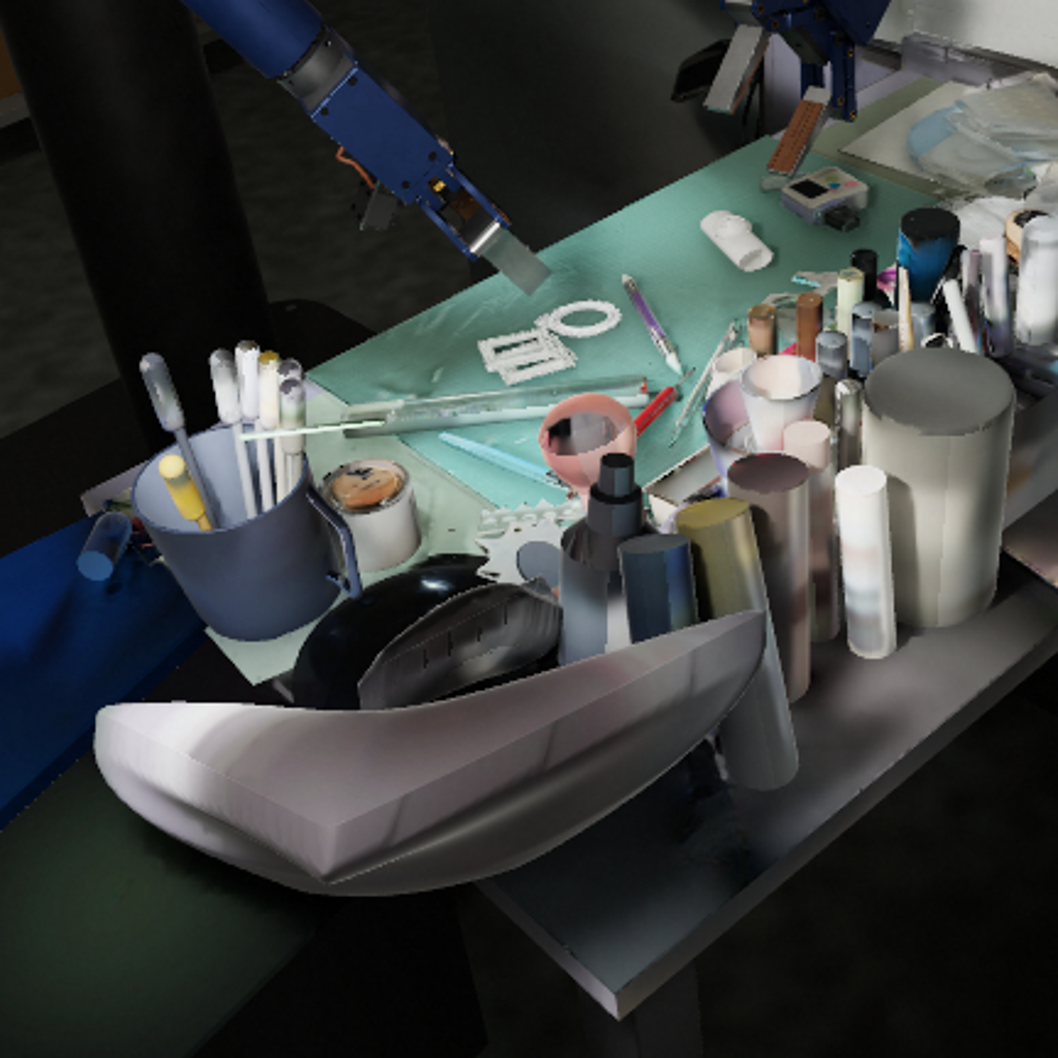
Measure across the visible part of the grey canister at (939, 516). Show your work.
Actual size: about 14.3 cm
Edge pixels: (939, 347), (939, 626)
Size in the image = 626 - 347 = 279 px
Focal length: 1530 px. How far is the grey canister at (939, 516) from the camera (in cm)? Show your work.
Depth = focal length * actual size / size in the image = 1530 * 14.3 / 279 = 78.4 cm
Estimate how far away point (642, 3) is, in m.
1.653
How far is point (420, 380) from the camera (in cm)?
101.0
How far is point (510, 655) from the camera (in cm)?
74.9
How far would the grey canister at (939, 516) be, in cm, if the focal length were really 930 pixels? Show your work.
Depth = focal length * actual size / size in the image = 930 * 14.3 / 279 = 47.7 cm
